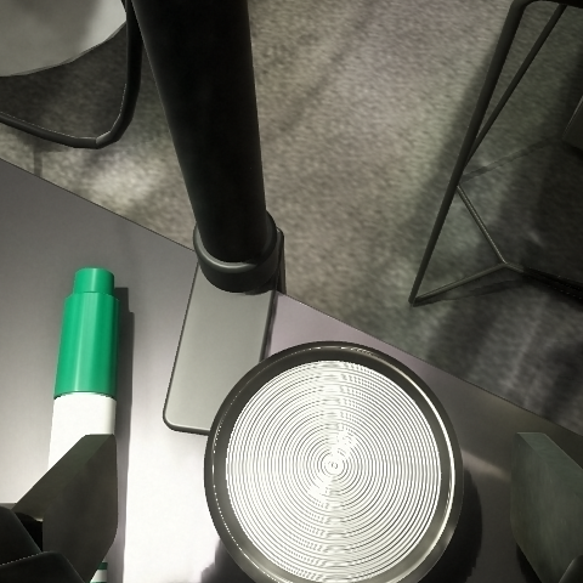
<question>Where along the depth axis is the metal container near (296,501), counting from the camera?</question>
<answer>0.14 m</answer>
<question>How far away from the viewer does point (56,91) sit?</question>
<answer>1.33 m</answer>
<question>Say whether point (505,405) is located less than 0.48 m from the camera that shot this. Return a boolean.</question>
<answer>true</answer>
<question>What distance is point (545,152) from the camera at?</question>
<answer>1.25 m</answer>
